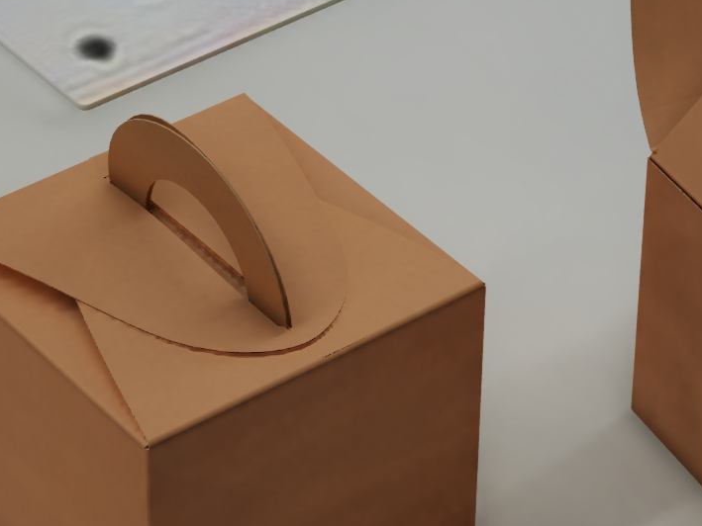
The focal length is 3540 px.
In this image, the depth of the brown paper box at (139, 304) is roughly 79.9 centimeters.
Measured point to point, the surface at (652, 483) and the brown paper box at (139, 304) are 15.6 centimeters apart.
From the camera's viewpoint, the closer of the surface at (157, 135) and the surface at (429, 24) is the surface at (157, 135).
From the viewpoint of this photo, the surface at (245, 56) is 102.5 centimeters away.
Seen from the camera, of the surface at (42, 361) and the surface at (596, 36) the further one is the surface at (596, 36).
